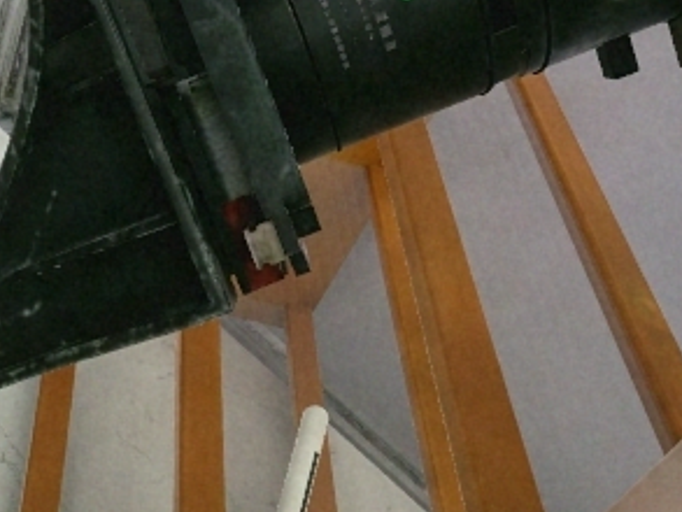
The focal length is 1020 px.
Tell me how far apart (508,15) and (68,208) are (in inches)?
4.21

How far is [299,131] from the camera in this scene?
8.97 inches

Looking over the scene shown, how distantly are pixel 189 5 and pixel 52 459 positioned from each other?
40.1 centimetres

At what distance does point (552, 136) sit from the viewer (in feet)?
1.573

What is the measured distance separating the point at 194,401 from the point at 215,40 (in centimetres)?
26.4

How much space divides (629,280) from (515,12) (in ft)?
0.689

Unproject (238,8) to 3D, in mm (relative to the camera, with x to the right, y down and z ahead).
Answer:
(-21, -52, 213)

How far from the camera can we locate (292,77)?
0.219m

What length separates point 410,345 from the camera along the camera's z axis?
544mm

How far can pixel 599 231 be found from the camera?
0.429 meters

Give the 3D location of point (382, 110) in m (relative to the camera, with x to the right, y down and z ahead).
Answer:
(0.009, -0.032, 0.231)

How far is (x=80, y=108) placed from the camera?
227mm

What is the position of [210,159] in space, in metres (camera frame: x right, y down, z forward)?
(-0.029, -0.022, 0.225)

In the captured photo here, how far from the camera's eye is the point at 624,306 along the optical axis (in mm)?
394

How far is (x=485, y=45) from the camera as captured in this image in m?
0.226

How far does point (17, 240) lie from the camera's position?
23.1 centimetres
